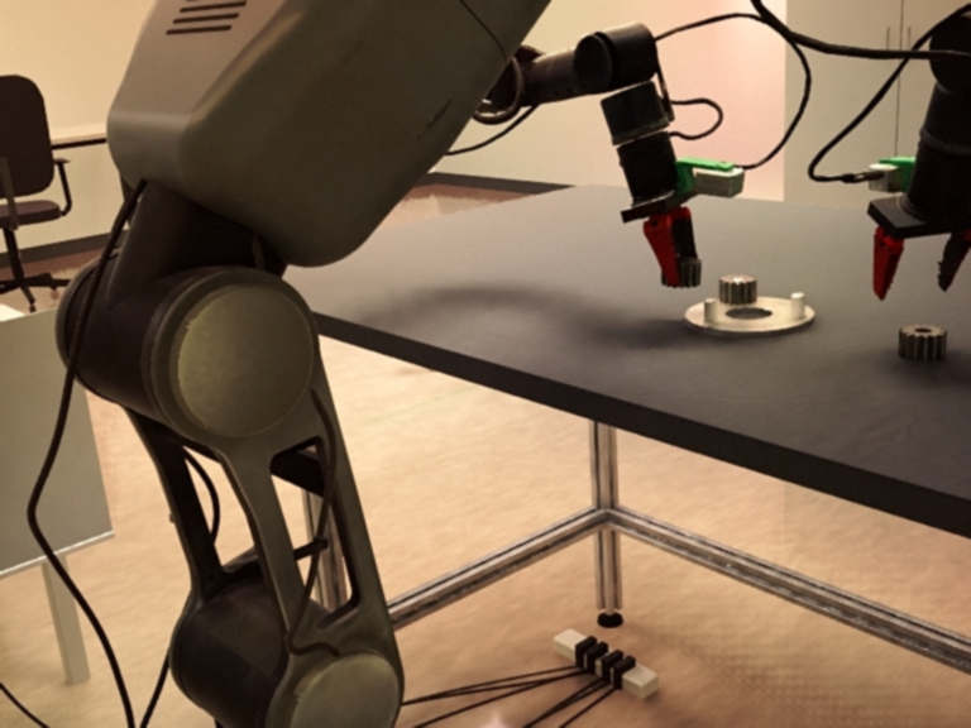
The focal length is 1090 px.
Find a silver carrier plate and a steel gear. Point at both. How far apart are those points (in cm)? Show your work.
Silver carrier plate: pixel (701, 314), depth: about 120.4 cm
Steel gear: pixel (744, 293), depth: about 122.3 cm
Offset in the image plane: about 5.7 cm
Depth offset = 122.3 - 120.4 = 1.9 cm
Distance = sqrt(offset in the image plane^2 + depth offset^2) = sqrt(5.7^2 + 1.9^2) = 6.0 cm
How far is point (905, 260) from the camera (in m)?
1.399
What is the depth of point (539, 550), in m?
2.098
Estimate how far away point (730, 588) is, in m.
2.387
